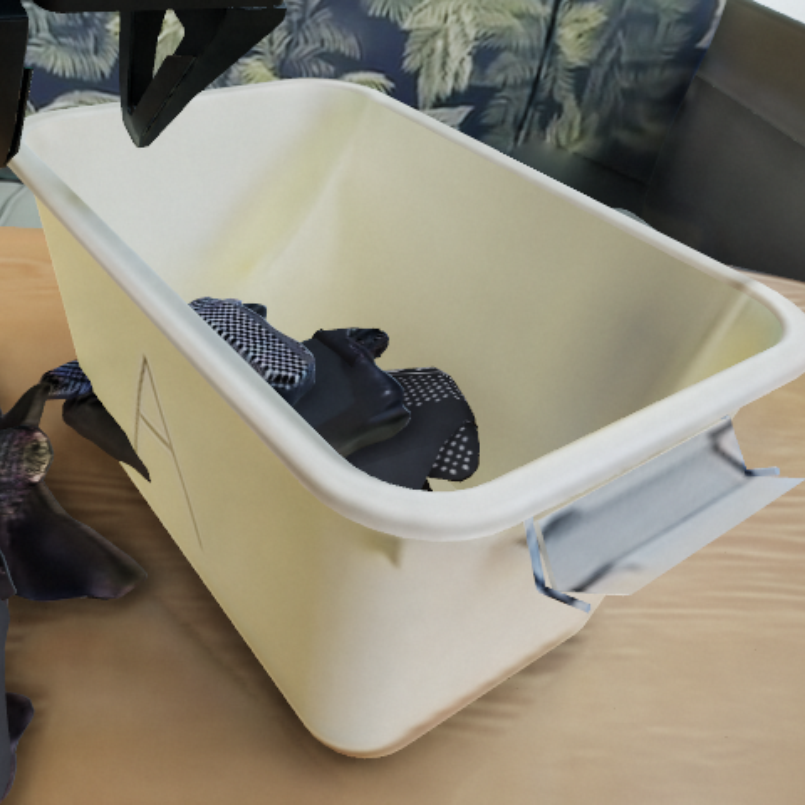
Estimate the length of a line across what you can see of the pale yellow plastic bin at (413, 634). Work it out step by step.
Physical size ≈ 21.7 cm
Edges: (136, 486), (575, 191)
Size in pixels = √((575 − 136)² + (486 − 191)²) = 529 px
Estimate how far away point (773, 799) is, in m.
0.28
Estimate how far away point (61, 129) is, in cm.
34.2
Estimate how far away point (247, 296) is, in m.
0.44
